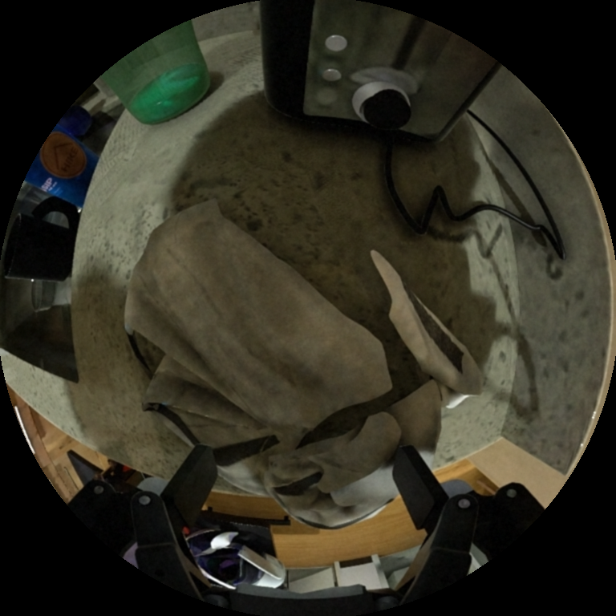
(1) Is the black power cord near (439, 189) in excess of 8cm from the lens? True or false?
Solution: True.
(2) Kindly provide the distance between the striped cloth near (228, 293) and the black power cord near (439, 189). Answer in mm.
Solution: Around 146mm.
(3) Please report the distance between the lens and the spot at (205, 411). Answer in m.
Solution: Around 0.094m.
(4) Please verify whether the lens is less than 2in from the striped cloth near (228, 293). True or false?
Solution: False.
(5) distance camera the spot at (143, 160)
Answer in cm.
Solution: Around 11.7cm.
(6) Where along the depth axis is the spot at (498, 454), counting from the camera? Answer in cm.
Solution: Around 14.0cm.
